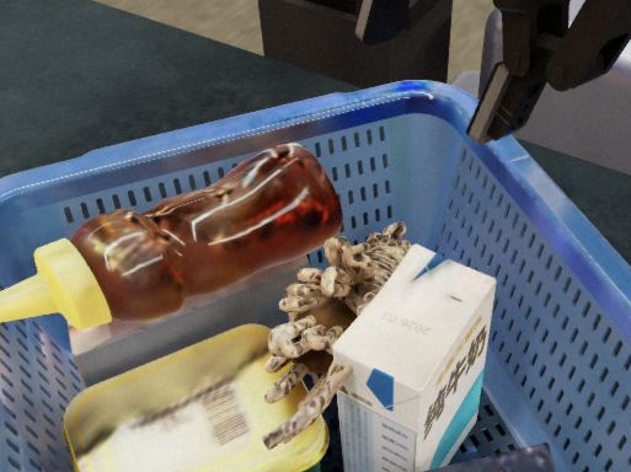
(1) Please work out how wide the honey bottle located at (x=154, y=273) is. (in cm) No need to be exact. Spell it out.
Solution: Four centimetres.
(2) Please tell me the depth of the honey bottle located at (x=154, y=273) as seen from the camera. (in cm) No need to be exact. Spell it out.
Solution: Thirty-one centimetres.
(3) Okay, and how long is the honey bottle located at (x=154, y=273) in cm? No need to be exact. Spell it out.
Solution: Eleven centimetres.
